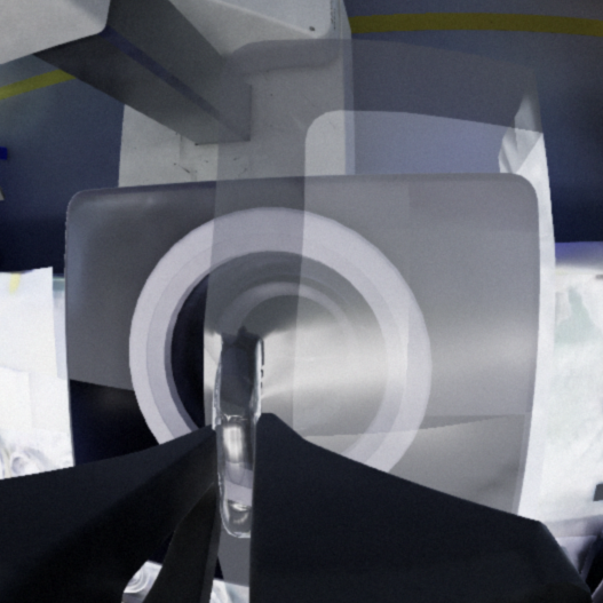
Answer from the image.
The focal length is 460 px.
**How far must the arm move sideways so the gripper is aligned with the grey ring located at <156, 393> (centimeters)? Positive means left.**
2.8

